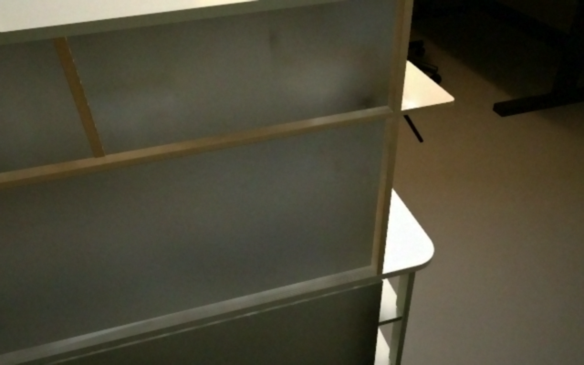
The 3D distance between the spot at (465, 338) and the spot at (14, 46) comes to 118.6 cm.
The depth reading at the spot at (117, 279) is 58.1 cm.
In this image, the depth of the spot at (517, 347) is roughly 119.4 cm.
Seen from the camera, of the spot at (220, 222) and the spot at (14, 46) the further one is the spot at (220, 222).
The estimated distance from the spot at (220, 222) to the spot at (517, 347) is 97.5 cm.
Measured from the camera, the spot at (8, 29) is 37.9 cm away.
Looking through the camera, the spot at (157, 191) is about 52.2 cm away.
